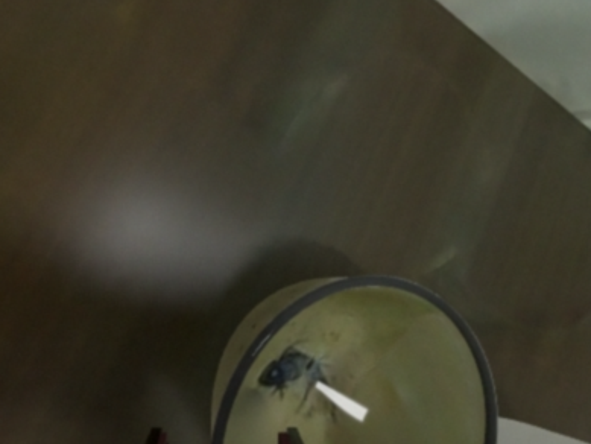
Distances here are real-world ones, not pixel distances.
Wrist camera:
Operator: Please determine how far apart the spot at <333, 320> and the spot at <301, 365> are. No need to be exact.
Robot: about 3 centimeters
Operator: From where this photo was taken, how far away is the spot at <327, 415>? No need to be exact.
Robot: about 16 centimeters
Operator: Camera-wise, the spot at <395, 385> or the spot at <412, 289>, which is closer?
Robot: the spot at <412, 289>
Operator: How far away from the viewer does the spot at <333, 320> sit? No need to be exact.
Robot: about 16 centimeters
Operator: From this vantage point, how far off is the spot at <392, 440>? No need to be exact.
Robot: about 16 centimeters
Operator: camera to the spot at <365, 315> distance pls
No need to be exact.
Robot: about 16 centimeters
